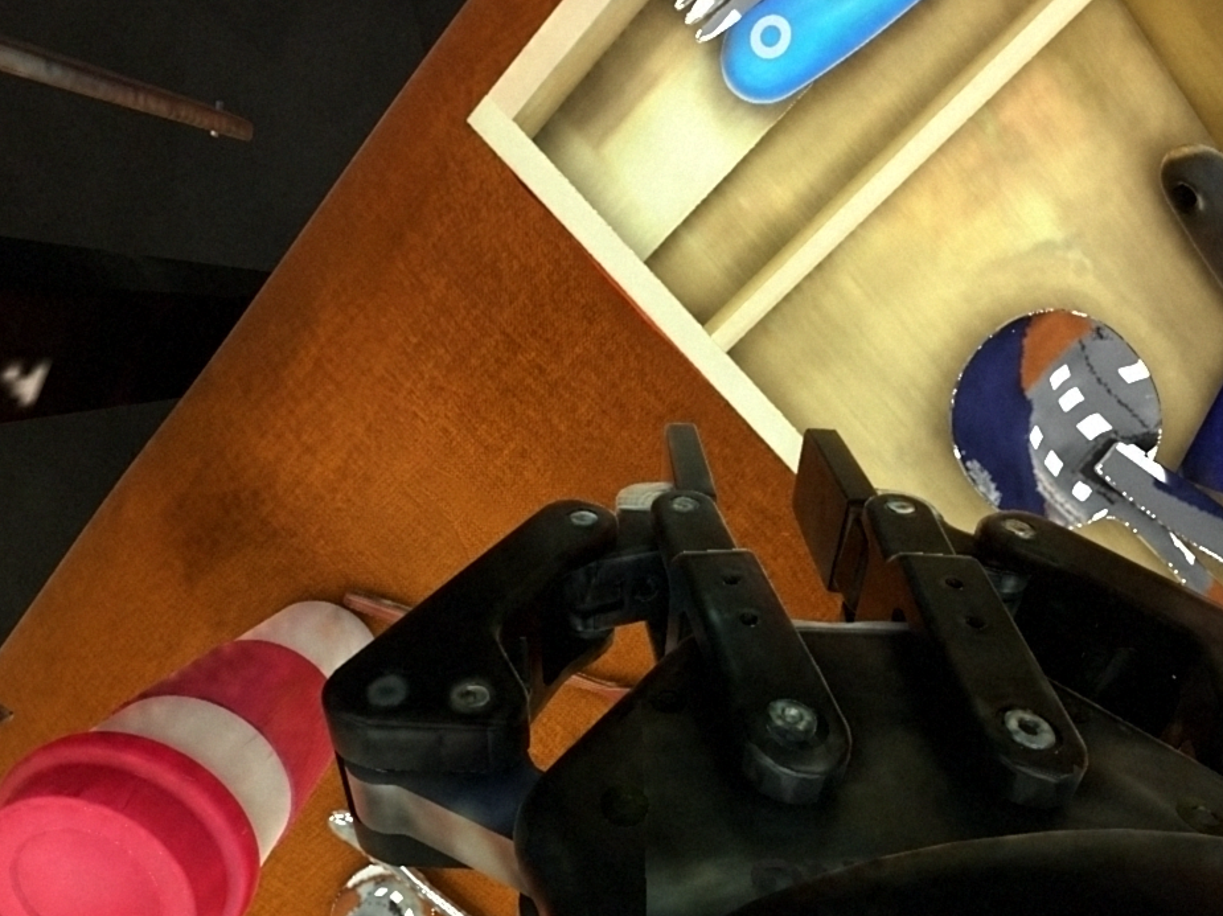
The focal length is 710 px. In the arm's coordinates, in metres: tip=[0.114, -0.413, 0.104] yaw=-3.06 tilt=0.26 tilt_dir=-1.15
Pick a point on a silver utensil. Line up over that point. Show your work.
Silver utensil: at (1127, 467)
Spot straight below the gripper: (706, 391)
Error right in the image: about 0.127 m
Error up in the image: about -0.006 m
Image right, in the arm's axes = (cos(yaw), sin(yaw)) = (cos(-3.06), sin(-3.06)) = (-0.997, -0.082)
Image up, in the arm's axes = (-sin(yaw), cos(yaw)) = (0.082, -0.997)
Move = error right * image right + error up * image up = 0.127 * (-0.997, -0.082) + (-0.006) * (0.082, -0.997) = (-0.127, -0.004) m
New position = tip + move = (0.114, -0.413) + (-0.127, -0.004) = (-0.013, -0.417) m
Distance to move = sqrt((-0.127)^2 + (-0.004)^2) = 0.127 m
Lined up before moving (within 0.02 m)? 0.127 >= 0.02, so no
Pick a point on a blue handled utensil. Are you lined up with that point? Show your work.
Blue handled utensil: at (821, 15)
Spot straight below the gripper: (706, 391)
Error right in the image: about 0.016 m
Error up in the image: about 0.108 m
Image right, in the arm's axes = (cos(yaw), sin(yaw)) = (cos(-3.06), sin(-3.06)) = (-0.997, -0.082)
Image up, in the arm's axes = (-sin(yaw), cos(yaw)) = (0.082, -0.997)
Move = error right * image right + error up * image up = 0.016 * (-0.997, -0.082) + 0.108 * (0.082, -0.997) = (-0.007, -0.109) m
New position = tip + move = (0.114, -0.413) + (-0.007, -0.109) = (0.107, -0.522) m
Distance to move = sqrt((-0.007)^2 + (-0.109)^2) = 0.109 m
Lined up (within 0.02 m)? 0.109 >= 0.02, so no
